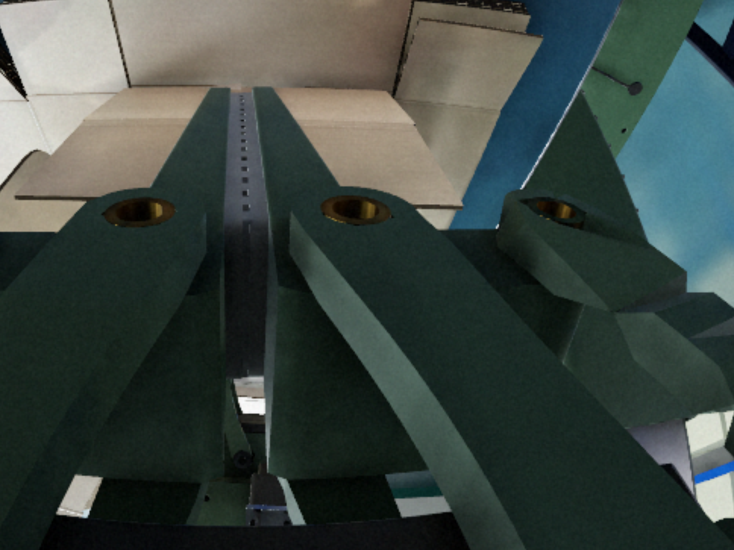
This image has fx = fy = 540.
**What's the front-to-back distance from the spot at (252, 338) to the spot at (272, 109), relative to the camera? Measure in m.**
Roughly 0.031 meters.

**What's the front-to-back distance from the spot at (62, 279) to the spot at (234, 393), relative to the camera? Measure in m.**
Roughly 0.272 meters.

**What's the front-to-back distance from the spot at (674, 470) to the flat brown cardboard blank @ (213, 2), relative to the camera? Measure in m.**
Roughly 0.141 meters.

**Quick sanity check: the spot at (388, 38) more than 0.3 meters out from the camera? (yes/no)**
No.

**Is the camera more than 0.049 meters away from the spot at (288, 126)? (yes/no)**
Yes.

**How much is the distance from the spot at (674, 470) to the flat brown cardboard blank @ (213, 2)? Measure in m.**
Roughly 0.193 meters.

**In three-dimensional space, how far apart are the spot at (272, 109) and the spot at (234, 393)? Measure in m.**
Roughly 0.241 meters.

